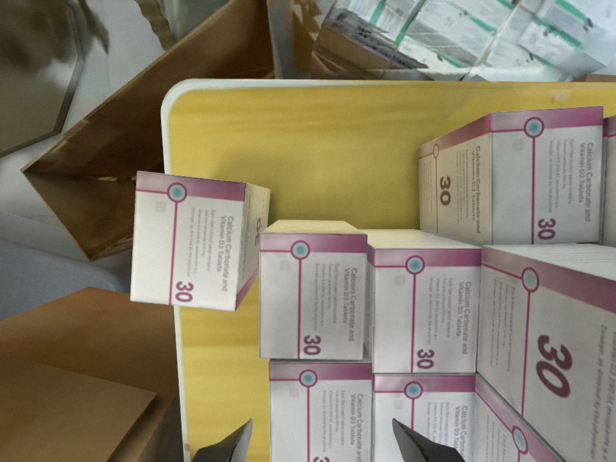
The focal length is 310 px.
Query: Would moving the gripper 10 cm in its pointing direction leave it still before the point at (12, 347)? Reply YES or NO.
Result: YES
Query: Which side of the fingers is the point at (125, 379) on, and how far over? Use a full sentence.
Result: To line the gripper up with the point at (125, 379), it needs to move 19.0 cm to the left.
Query: The point at (445, 257) right of the gripper? Reply YES or NO.
Result: YES
Query: To point directly at the point at (445, 257), which way does the arm need to shift in the wrist camera view, upward or downward? Use a full sentence.
Result: Seen from the hand camera, aiming at the point at (445, 257) calls for a shift up.
Query: Report the depth value at the point at (125, 379). Use a full sentence.
Result: The range from the camera to the point at (125, 379) is 31.6 cm.
